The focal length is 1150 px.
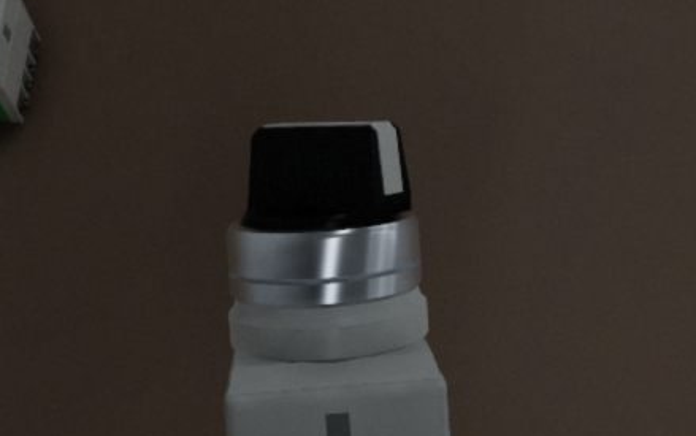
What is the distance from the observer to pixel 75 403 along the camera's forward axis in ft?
1.022

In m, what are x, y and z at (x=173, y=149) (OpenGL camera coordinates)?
(-0.051, 0.020, -0.337)

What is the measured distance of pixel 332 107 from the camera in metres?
0.343

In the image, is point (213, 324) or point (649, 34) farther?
point (649, 34)

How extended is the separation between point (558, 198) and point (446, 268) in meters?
0.040

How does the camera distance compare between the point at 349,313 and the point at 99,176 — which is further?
the point at 99,176

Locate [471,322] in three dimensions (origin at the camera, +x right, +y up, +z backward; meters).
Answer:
(0.034, -0.029, -0.321)

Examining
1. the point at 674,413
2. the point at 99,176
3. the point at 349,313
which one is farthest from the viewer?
the point at 99,176

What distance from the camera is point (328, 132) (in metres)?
0.162

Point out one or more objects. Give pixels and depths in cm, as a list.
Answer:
- white switch (306,316): 15.8 cm

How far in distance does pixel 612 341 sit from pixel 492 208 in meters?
0.050

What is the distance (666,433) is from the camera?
0.311 metres

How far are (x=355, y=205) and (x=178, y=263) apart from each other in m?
0.174

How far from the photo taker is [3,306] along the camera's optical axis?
1.050 feet

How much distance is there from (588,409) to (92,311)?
0.139 meters

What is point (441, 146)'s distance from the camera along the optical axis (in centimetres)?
33.9

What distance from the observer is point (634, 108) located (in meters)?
0.344

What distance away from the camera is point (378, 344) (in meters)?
0.159
